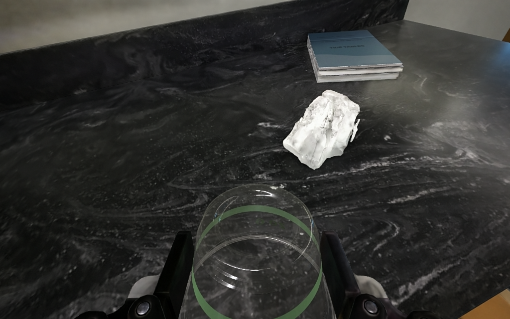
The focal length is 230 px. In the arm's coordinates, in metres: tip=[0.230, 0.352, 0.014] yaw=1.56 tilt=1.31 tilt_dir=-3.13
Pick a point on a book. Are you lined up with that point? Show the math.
Book: pixel (326, 73)
Going straight down, the gripper lands at: (264, 274)
Offset right in the image ~ 0.132 m
Offset up in the image ~ 0.353 m
Image right, in the arm's axes = (cos(yaw), sin(yaw)) = (cos(1.56), sin(1.56)) = (0.011, 1.000)
Image up, in the arm's axes = (-sin(yaw), cos(yaw)) = (-1.000, 0.011)
Move = offset right * image right + offset up * image up = 0.132 * (0.011, 1.000) + 0.353 * (-1.000, 0.011) = (-0.352, 0.136) m
Target = tip + move = (0.230, 0.352) + (-0.352, 0.136) = (-0.122, 0.488) m
Distance to move = sqrt((-0.352)**2 + 0.136**2) = 0.377 m
Lined up (within 0.02 m)? 0.377 >= 0.02, so no
